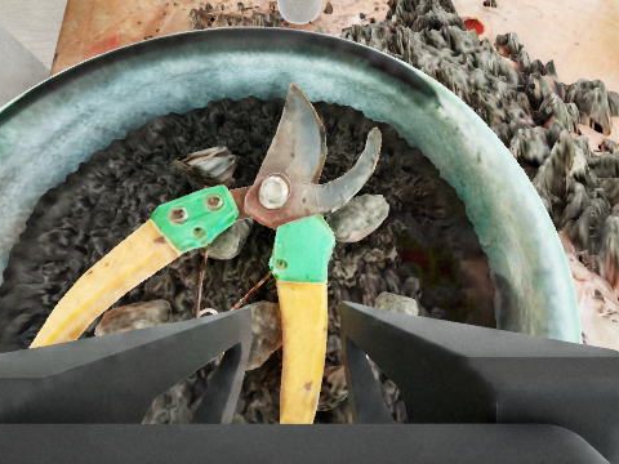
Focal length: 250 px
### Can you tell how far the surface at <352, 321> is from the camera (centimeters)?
7.2

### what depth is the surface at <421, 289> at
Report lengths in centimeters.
13.2

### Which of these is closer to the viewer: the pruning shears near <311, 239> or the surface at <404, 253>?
pruning shears near <311, 239>

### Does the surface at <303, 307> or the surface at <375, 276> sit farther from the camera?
surface at <375, 276>

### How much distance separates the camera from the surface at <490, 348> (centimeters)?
2.7

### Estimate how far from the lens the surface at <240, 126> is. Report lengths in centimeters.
16.2

